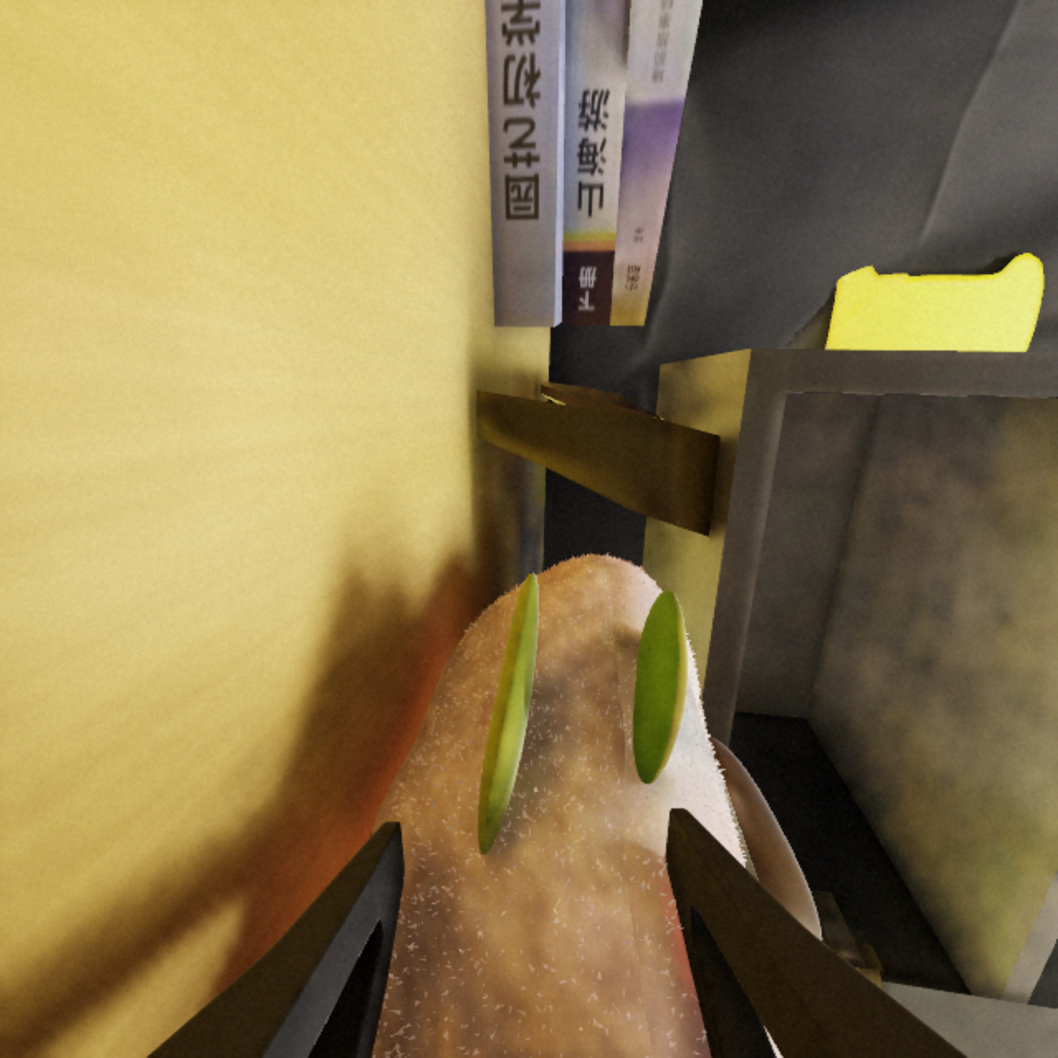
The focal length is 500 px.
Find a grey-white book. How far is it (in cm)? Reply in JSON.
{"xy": [592, 81], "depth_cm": 24.4}
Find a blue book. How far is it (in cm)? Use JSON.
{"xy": [514, 108], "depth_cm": 22.8}
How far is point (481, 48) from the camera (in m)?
0.214
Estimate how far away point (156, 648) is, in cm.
6.8
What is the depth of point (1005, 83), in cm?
59.7
